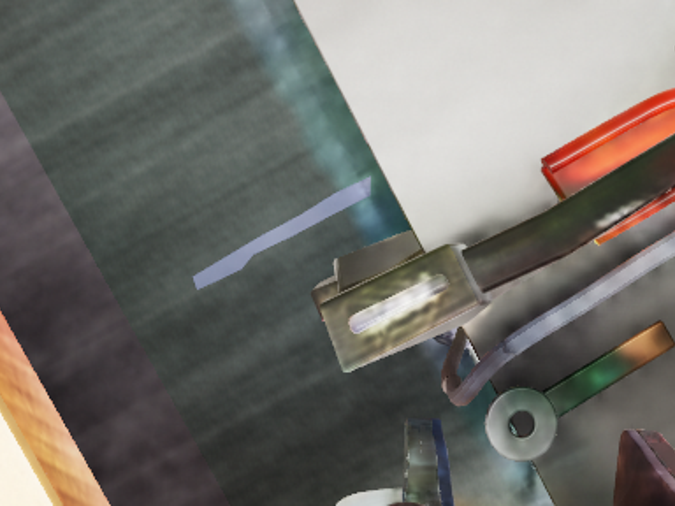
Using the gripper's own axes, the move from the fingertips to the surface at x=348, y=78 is 3.7cm to the left, 7.7cm up and 6.8cm forward.
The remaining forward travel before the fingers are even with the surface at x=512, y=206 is 6.2cm.
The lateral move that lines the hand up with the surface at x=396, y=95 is 2.5cm to the left.
